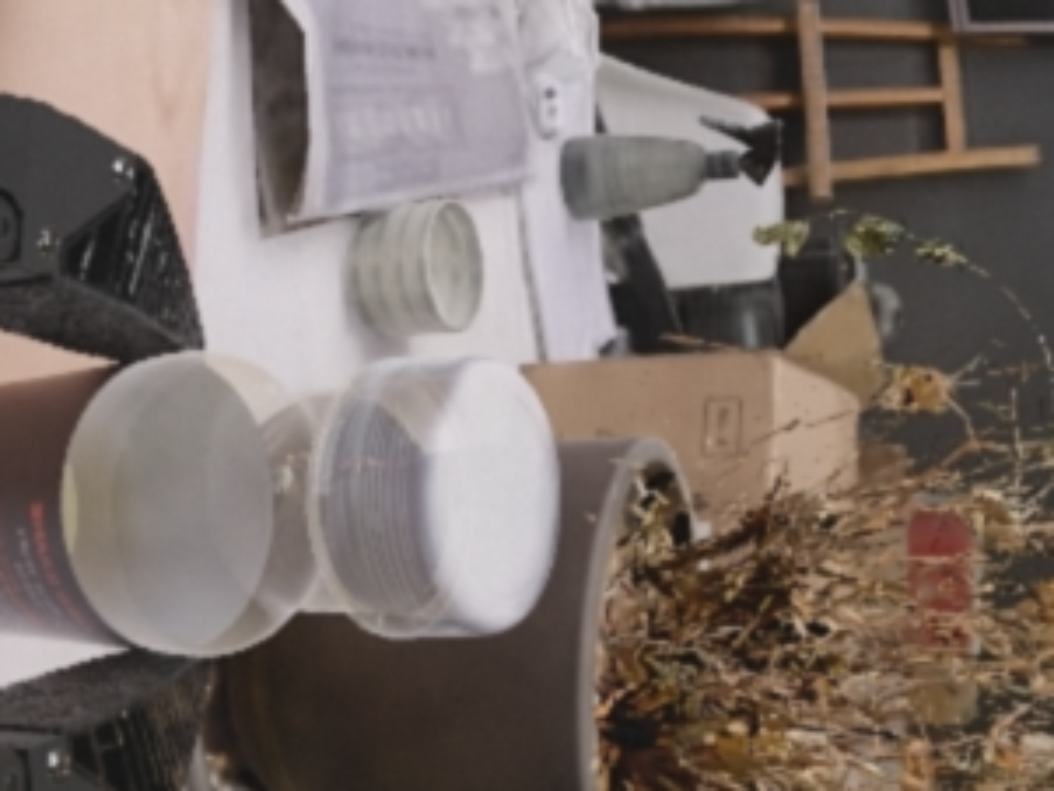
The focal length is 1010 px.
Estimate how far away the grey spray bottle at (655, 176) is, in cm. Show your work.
Actual span: about 13.7 cm
Edges: (561, 176), (707, 176)
Span in the image = 707 - 561 = 146 px
Distance = focal length * actual span / span in the image = 1010 * 13.7 / 146 = 94.8 cm
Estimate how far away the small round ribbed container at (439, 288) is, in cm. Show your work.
Actual span: about 8.1 cm
Edges: (409, 203), (422, 335)
Span in the image = sqrt((422 - 409)^2 + (335 - 203)^2) = 133 px
Distance = focal length * actual span / span in the image = 1010 * 8.1 / 133 = 61.5 cm
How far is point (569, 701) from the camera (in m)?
0.376
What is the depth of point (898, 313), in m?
1.953
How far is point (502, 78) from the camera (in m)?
0.757
